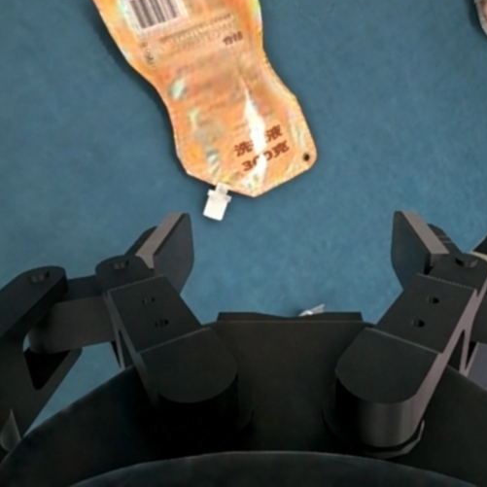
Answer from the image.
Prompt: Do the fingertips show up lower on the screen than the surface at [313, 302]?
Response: no

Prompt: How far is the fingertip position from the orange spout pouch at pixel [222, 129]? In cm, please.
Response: 17.3

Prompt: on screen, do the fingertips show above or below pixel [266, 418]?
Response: above

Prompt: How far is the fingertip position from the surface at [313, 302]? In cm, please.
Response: 25.0

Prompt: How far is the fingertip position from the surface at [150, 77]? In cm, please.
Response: 19.3

